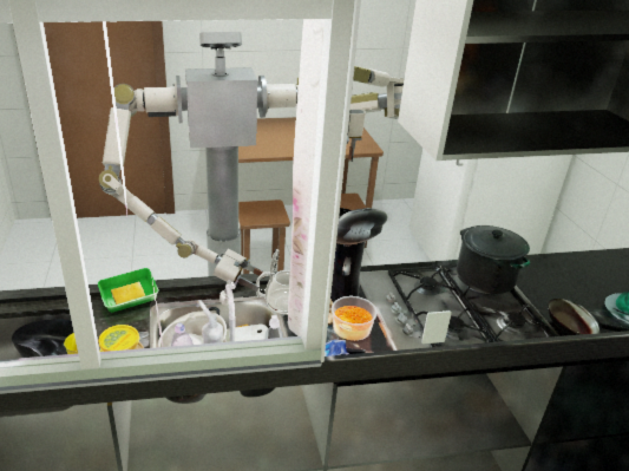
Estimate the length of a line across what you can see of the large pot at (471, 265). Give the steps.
Physical size ≈ 22.4 cm
Opposite edges: (457, 263), (517, 278)
Size in pixels = √((517 - 457)² + (278 - 263)²) = 62 px
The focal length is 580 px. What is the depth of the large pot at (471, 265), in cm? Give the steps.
Depth = focal length · physical size / size in pixels = 580 · 22.4 / 62 = 209.5 cm
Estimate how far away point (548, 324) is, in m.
2.136
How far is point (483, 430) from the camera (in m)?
2.327
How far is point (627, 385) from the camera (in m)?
2.549
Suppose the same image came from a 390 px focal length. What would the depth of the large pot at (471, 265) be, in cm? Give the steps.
Depth = focal length · physical size / size in pixels = 390 · 22.4 / 62 = 140.9 cm
